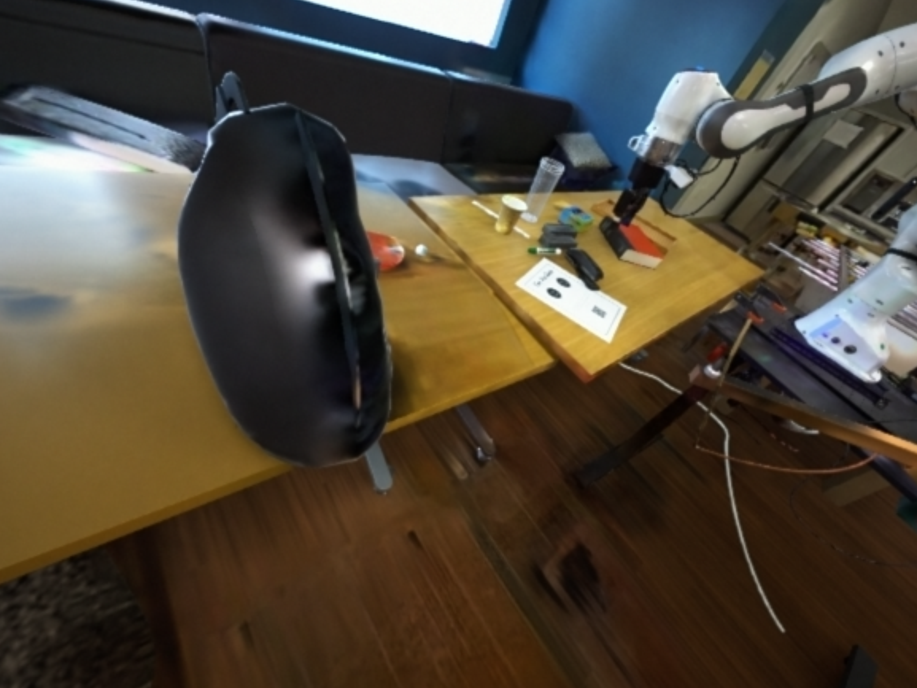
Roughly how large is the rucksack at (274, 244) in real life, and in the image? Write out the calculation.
Actual size ≈ 44.4 cm
Edge pixels: (239, 79), (322, 467)
Apparent size = √((322 − 239)² + (467 − 79)²) = 397 px
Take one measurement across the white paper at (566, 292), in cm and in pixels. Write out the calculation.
Actual size ≈ 28.1 cm
Edge pixels: (530, 270), (618, 325)
Apparent size = √((618 − 530)² + (325 − 270)²) = 104 px
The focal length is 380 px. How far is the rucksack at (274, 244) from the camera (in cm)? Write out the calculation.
Depth = focal length × actual size / apparent size = 380 × 44.4 / 397 = 42.5 cm
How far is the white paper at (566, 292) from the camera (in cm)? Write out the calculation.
Depth = focal length × actual size / apparent size = 380 × 28.1 / 104 = 102.7 cm
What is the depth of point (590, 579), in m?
1.27
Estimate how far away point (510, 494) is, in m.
1.39
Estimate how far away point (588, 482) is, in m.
1.45
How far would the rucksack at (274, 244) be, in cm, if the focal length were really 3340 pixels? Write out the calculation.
Depth = focal length × actual size / apparent size = 3340 × 44.4 / 397 = 373.5 cm
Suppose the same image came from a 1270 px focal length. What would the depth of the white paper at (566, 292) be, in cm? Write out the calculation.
Depth = focal length × actual size / apparent size = 1270 × 28.1 / 104 = 343.1 cm
